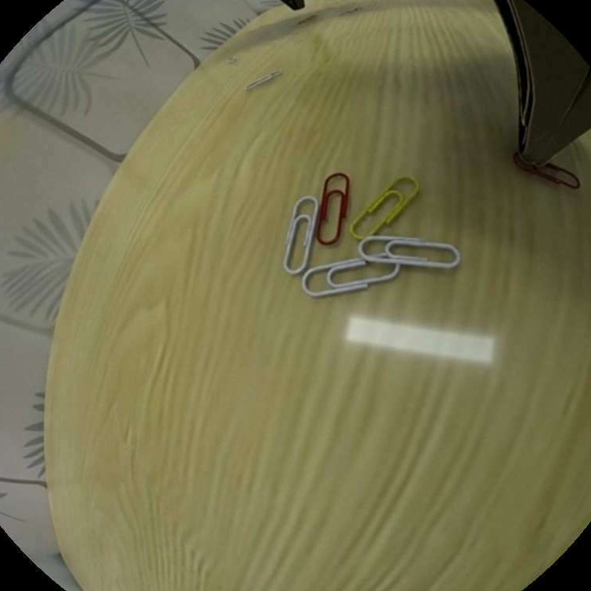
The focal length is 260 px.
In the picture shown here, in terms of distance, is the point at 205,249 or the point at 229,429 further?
the point at 205,249

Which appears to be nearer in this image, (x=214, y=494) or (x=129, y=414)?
(x=214, y=494)

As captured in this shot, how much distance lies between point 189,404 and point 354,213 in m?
0.087

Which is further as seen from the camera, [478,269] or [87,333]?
[87,333]

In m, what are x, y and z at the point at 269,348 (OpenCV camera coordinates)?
(-0.008, 0.016, 0.076)

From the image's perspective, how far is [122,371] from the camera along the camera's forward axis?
106mm

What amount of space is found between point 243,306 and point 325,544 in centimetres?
8.2

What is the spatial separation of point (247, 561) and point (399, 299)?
10.5cm

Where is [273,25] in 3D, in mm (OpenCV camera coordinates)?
(-27, -343, 197)

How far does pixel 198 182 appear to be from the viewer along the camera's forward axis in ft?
0.392

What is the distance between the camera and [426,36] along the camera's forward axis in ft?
0.295

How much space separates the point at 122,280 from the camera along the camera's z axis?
0.417 ft

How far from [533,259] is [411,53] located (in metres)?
0.133

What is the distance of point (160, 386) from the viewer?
0.092 m

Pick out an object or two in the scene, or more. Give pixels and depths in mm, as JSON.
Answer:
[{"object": "white paper clip", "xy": [340, 287], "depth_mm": 70}, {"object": "red paper clip", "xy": [536, 169], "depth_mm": 51}]

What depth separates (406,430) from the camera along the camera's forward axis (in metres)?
0.054

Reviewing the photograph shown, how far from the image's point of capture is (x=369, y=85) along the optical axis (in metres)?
0.093

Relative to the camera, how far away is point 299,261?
0.080m
